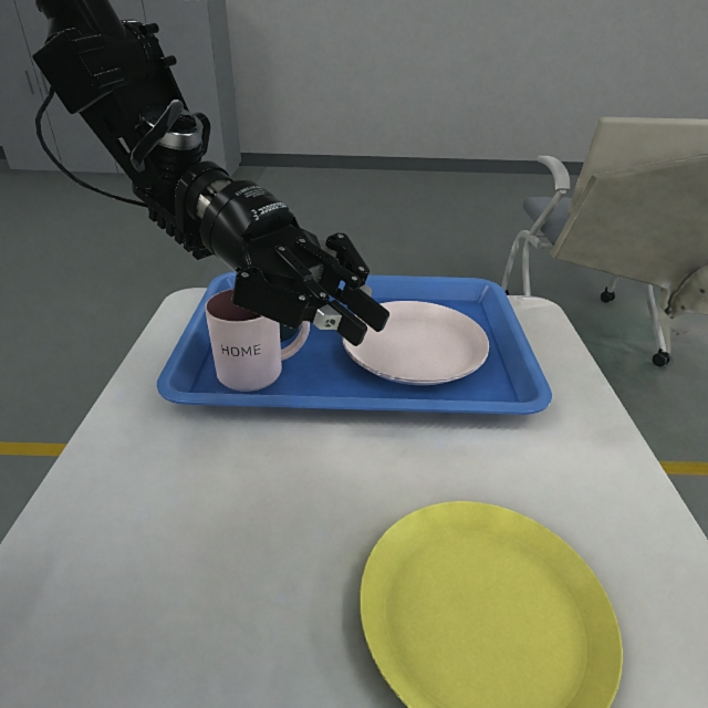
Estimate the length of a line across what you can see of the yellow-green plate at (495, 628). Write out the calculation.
Physical size ≈ 18.4 cm
Edge pixels: (359, 604), (611, 604)
Size in the image = 611 - 359 = 252 px
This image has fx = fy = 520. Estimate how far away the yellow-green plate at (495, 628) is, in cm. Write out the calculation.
Depth = focal length * physical size / size in the image = 520 * 18.4 / 252 = 38.0 cm
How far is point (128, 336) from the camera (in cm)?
205.2
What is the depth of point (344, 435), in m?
0.544
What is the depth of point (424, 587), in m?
0.399
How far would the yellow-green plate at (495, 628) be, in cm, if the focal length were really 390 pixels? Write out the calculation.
Depth = focal length * physical size / size in the image = 390 * 18.4 / 252 = 28.5 cm
